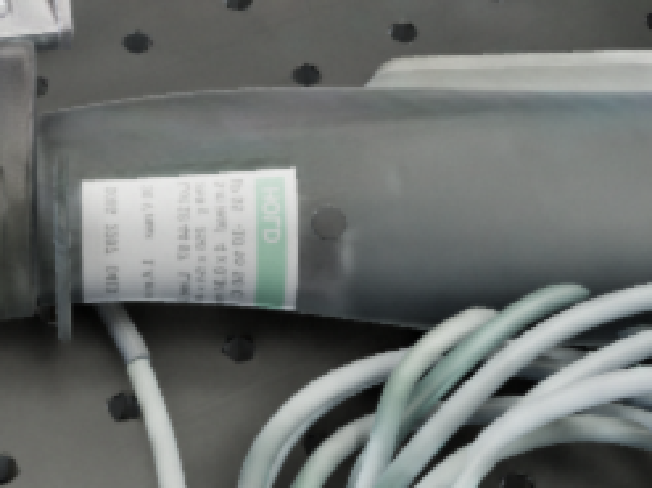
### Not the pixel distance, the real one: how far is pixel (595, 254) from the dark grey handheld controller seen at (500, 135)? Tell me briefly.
Straight line: 1.1 inches.

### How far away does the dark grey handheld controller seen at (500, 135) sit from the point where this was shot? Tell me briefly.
I'd estimate 14.0 inches.

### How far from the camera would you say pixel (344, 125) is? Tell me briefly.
The depth is 14.1 inches.

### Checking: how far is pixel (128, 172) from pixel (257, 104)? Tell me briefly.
Roughly 1.1 inches.

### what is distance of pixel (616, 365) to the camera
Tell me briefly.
About 13.4 inches.

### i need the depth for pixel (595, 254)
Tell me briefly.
Looks like 13.8 inches.

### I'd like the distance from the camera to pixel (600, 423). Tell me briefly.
13.5 inches or so.

